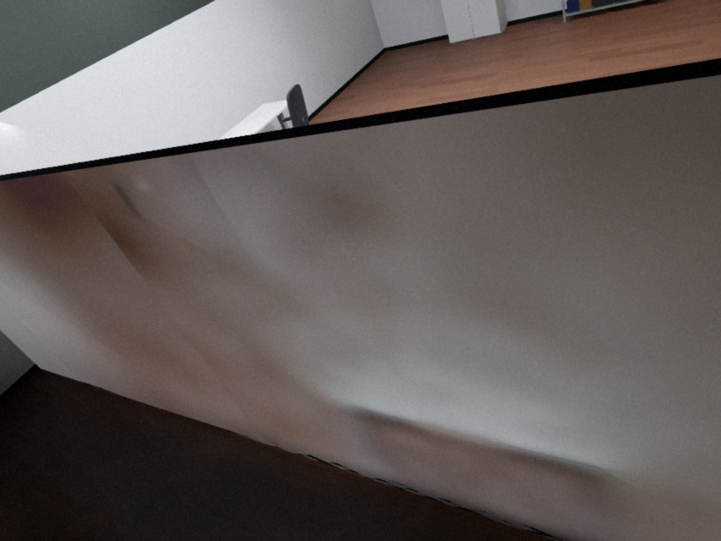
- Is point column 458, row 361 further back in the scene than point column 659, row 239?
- yes
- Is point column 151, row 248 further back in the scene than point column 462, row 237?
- yes
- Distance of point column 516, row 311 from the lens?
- 1.53 meters
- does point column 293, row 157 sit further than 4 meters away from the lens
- no
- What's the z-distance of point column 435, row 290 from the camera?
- 1.63 meters
